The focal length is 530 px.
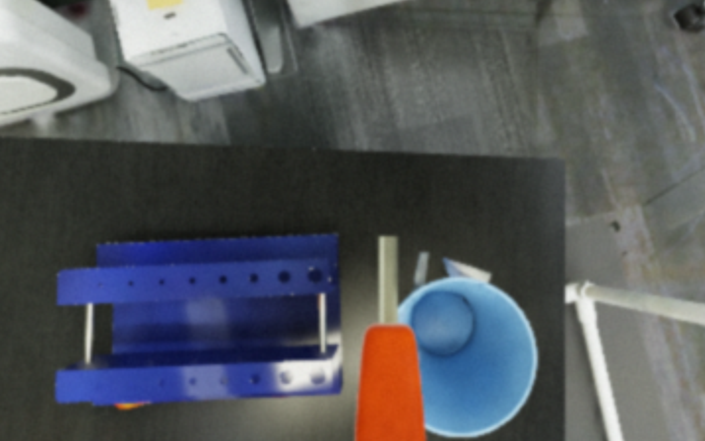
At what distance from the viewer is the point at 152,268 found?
390 millimetres

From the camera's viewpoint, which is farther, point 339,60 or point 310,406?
point 339,60

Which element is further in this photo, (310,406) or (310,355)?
(310,406)

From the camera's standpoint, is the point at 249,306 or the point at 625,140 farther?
the point at 625,140

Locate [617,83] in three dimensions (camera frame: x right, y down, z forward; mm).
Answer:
(724, -378, 1373)

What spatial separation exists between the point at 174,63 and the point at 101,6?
502mm

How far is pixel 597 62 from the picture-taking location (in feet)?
4.518

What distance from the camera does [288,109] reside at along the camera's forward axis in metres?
1.431

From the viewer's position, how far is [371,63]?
1.417 metres

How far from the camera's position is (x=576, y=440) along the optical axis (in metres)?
1.379

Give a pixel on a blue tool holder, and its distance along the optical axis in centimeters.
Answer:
(227, 345), 46.6 centimeters

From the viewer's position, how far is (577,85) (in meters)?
1.380

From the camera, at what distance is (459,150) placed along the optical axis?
4.595ft

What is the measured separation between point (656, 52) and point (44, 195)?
148.1 centimetres

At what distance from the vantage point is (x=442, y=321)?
1.476ft

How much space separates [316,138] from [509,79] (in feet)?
1.796

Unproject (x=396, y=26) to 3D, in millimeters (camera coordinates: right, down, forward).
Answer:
(127, -542, 1413)

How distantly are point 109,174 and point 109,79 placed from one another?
3.594ft
